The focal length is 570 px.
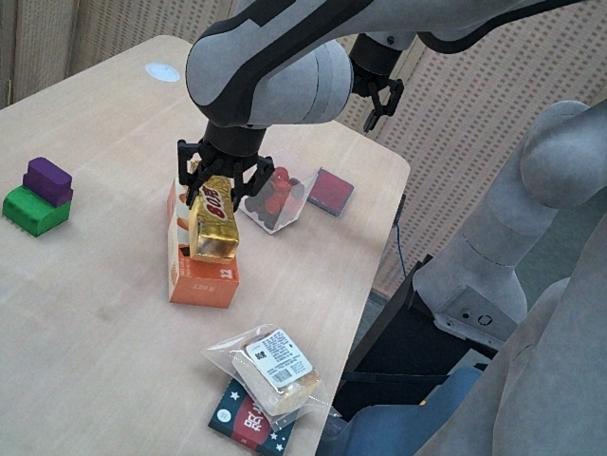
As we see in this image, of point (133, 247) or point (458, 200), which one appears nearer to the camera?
point (133, 247)

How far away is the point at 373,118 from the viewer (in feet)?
3.210

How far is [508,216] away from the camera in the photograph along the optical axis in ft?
2.876

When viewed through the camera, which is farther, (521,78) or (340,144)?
(521,78)

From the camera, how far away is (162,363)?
0.721 m

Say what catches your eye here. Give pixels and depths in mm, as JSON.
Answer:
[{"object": "purple toy block", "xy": [52, 182], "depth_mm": 774}, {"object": "gold snack packet", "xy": [218, 240], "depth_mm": 753}, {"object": "bread", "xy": [272, 385], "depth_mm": 683}, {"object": "white round disc", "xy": [166, 69], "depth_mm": 1274}]

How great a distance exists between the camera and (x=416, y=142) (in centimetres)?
173.4

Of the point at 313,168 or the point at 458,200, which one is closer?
the point at 313,168

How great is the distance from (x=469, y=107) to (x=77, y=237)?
119.6 cm

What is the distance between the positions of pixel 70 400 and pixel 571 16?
142.8 centimetres

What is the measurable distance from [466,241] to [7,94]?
123.4 centimetres

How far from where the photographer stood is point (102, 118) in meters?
1.054

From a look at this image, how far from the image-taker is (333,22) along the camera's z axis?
446 mm

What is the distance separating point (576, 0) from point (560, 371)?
20.28 inches

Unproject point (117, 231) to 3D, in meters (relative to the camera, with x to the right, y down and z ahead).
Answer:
(-0.280, 0.005, 0.859)

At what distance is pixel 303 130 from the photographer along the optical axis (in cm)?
131.4

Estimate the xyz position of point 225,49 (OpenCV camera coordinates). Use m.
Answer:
(-0.072, -0.163, 0.523)

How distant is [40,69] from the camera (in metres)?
1.698
